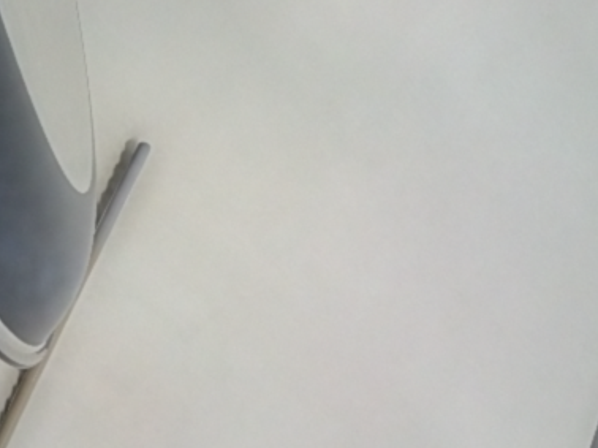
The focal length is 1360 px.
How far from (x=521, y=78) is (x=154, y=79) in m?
0.211

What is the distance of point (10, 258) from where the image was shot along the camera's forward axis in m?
0.203

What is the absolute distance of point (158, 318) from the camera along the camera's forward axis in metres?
0.445

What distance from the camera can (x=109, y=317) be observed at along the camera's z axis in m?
0.430

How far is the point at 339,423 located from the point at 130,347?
10.7 cm

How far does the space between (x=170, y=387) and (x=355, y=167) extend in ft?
0.401

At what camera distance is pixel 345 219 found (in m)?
0.514

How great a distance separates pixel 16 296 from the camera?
213 mm

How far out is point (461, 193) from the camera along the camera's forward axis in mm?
567

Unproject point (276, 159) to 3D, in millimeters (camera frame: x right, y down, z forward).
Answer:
(-8, -23, 488)

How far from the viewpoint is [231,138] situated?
472 millimetres

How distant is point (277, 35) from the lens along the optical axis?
0.490m

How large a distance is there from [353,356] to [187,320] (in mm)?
86

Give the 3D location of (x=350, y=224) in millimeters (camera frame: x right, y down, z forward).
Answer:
(19, 0, 516)

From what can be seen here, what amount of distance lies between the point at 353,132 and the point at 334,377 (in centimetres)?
9.3

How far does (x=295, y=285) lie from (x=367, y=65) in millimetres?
93

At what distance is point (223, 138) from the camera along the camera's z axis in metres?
0.469

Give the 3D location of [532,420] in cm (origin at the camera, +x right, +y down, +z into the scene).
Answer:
(10.2, 8.6, 60.2)
